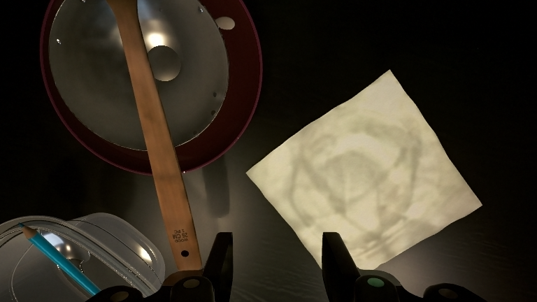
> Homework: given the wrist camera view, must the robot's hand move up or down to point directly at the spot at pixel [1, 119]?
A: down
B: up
B: up
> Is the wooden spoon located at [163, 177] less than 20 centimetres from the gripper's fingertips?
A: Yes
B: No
A: Yes
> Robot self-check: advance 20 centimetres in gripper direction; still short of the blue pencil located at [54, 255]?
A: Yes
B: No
B: No
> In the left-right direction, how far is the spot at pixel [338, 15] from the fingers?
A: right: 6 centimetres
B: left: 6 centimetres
A: right: 6 centimetres
